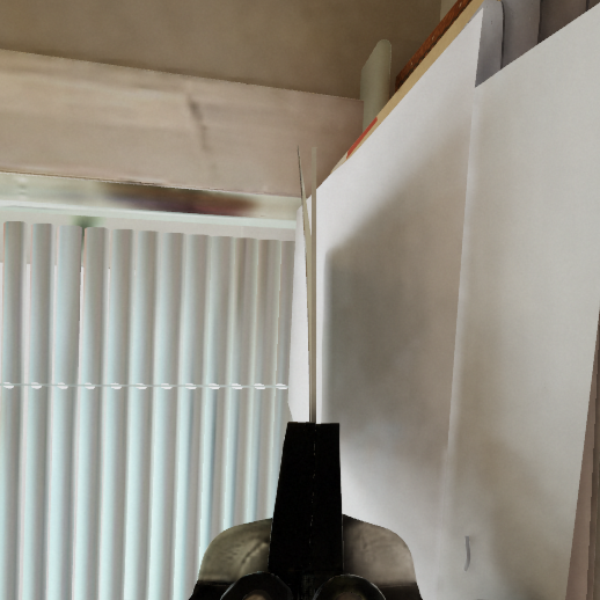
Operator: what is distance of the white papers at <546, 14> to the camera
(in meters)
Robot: Around 0.096 m
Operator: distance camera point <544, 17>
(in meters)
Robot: Around 0.096 m
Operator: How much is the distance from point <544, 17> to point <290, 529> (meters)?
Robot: Around 0.118 m
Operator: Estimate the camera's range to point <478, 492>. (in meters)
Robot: Around 0.087 m
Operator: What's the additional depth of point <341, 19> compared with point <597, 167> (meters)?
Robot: Around 0.324 m
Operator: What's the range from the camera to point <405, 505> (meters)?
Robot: Around 0.122 m
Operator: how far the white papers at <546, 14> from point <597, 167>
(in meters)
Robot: Around 0.058 m
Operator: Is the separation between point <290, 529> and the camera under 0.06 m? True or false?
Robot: False
